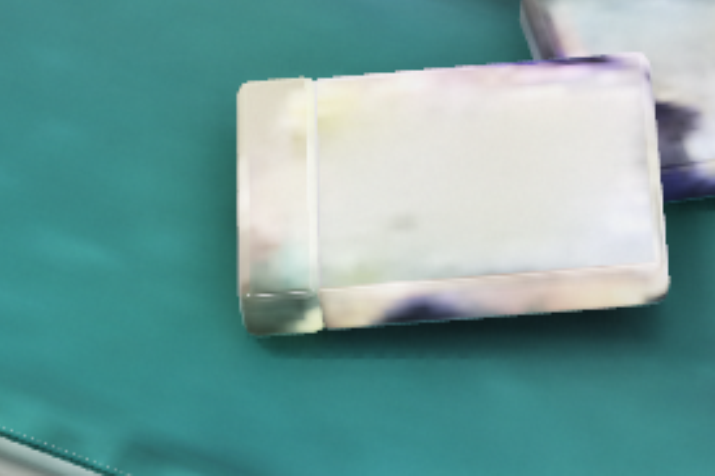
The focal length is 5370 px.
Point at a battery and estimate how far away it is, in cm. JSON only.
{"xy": [393, 222], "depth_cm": 42.3}
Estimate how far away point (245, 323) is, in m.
0.421
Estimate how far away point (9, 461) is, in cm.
41.5
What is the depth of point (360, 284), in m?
0.419
